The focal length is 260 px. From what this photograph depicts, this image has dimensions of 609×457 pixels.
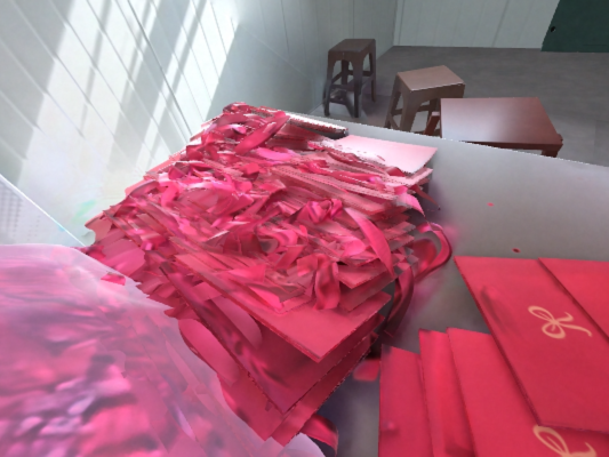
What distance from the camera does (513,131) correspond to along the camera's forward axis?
958 millimetres

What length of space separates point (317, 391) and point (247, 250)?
0.116m

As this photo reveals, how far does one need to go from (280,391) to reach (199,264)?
11.0cm

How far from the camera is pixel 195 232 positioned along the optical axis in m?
0.247

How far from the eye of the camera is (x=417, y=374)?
0.193 meters

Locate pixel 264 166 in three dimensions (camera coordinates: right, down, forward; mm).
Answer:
(-52, -79, 332)

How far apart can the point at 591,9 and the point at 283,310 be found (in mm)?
383

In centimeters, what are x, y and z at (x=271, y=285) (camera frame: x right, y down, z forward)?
(-2.5, 4.2, 19.4)

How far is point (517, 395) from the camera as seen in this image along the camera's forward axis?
0.573 feet

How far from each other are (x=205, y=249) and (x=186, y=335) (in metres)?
0.071

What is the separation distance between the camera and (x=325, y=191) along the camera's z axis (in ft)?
0.903

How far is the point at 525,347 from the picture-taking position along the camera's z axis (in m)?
0.194

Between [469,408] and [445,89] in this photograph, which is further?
[445,89]

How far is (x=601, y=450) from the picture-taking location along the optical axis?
0.154 meters

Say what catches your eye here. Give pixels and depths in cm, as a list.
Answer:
- stool [355,54]: 183.3 cm
- flat red gift bag [439,362]: 19.3 cm

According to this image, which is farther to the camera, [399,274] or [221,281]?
[399,274]

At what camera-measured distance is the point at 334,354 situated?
17.8 cm

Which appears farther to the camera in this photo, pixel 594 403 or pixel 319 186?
pixel 319 186
